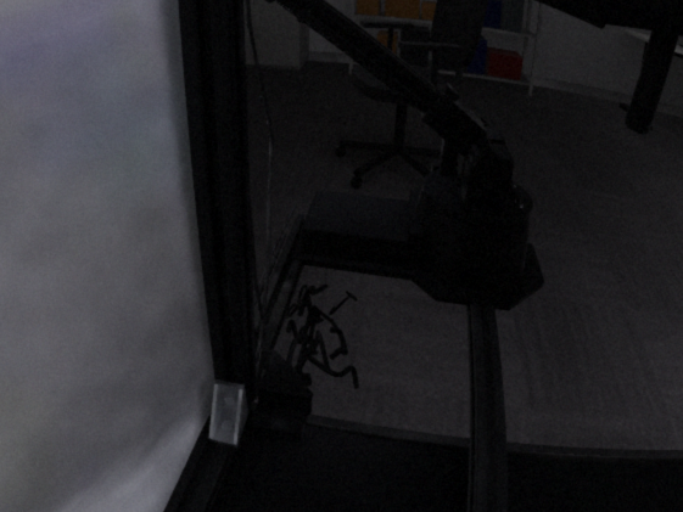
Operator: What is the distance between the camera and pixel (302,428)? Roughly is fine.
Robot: About 12 inches from the camera.
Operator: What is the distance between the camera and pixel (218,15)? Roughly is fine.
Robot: About 6 inches from the camera.
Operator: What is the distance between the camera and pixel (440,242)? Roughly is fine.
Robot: About 16 inches from the camera.
